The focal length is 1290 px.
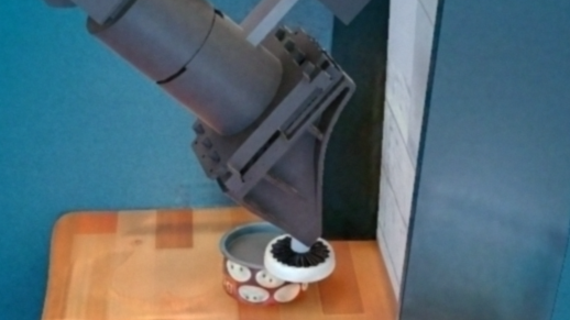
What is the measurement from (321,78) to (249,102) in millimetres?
44

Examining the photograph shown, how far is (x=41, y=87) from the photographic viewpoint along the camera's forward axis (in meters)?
0.981

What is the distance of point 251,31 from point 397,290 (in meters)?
0.250

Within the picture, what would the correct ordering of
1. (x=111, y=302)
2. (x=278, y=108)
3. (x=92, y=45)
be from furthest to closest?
1. (x=92, y=45)
2. (x=111, y=302)
3. (x=278, y=108)

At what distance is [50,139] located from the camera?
100.0 cm

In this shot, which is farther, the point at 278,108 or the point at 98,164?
the point at 98,164

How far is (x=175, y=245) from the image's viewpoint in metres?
0.978

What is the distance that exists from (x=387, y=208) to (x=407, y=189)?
0.079 meters

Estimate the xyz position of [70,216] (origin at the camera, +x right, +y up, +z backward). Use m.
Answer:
(-0.169, -0.044, -1.018)

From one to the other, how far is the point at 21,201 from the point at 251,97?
1.117ft

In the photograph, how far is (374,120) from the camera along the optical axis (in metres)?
0.943

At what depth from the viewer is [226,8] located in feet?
3.163

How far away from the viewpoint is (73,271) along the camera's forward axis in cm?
94.3

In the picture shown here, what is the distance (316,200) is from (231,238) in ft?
0.455

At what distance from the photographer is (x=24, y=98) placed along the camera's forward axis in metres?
0.984

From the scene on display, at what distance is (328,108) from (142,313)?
0.220 m

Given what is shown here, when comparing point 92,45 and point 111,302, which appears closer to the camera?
point 111,302

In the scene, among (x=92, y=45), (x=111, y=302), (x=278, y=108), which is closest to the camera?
(x=278, y=108)

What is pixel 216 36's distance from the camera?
732 mm

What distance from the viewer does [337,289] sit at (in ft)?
3.035

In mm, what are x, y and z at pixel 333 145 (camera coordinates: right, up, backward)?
(36, 11, -952)

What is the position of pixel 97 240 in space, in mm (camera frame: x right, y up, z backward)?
(-143, -61, -984)
